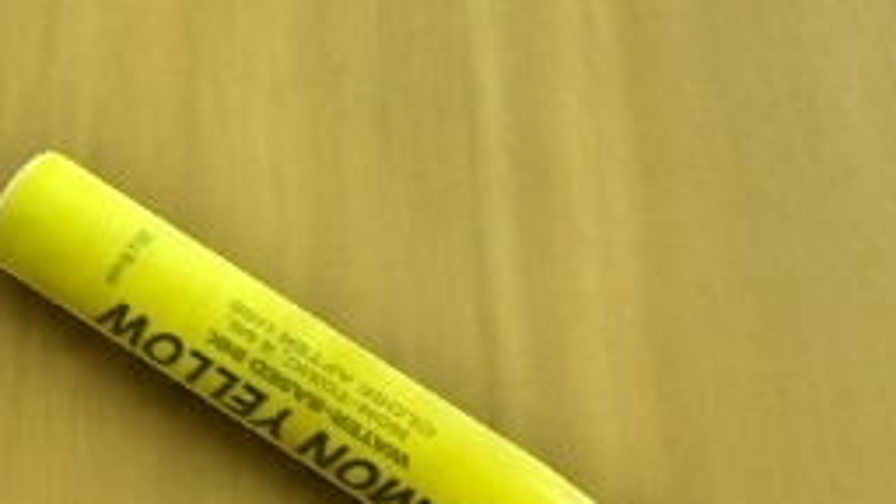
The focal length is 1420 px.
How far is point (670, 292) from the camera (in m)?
0.225
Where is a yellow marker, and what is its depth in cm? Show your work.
Position in the image: (250, 355)
Opposite edges: (255, 430), (325, 322)
Size in pixels = √((325 - 255)² + (430 - 322)²) = 129 px
Actual size ≈ 1.8 cm
Depth = focal length × actual size / size in pixels = 1420 × 1.8 / 129 = 19.8 cm
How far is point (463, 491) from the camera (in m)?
0.185
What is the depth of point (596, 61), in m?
0.244
